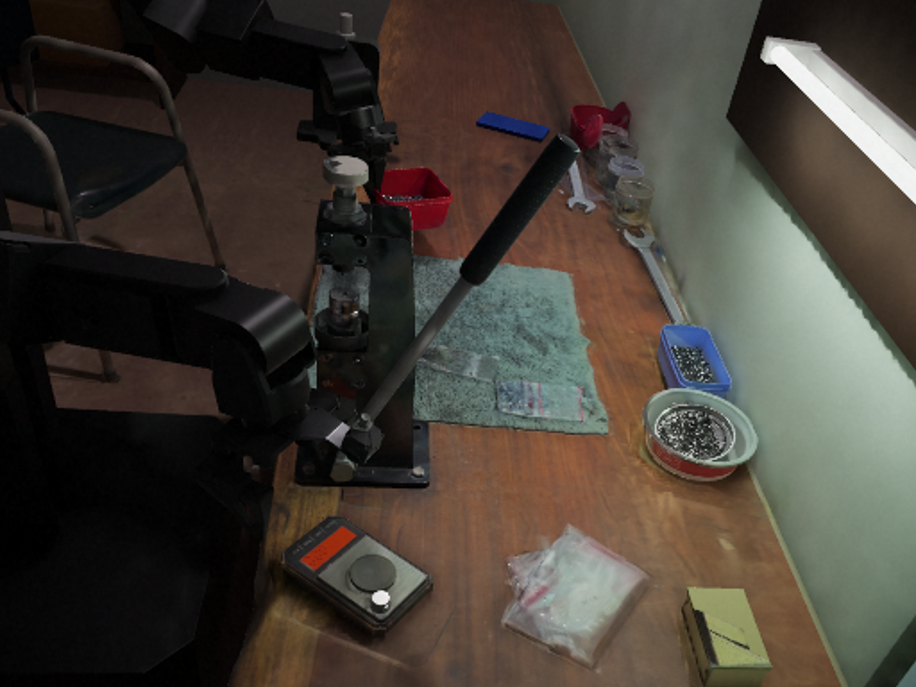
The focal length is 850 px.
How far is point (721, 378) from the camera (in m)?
1.173
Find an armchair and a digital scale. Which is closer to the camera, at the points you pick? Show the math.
Armchair: at (61, 156), depth ≈ 209.8 cm
Digital scale: at (349, 585), depth ≈ 81.8 cm
Depths: 81.8 < 209.8
Answer: digital scale
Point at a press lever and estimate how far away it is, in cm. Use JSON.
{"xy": [525, 208], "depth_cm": 73.7}
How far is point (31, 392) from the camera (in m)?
1.335
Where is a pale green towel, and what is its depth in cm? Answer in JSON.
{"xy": [525, 297], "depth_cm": 130.9}
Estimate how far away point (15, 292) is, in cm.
68.1
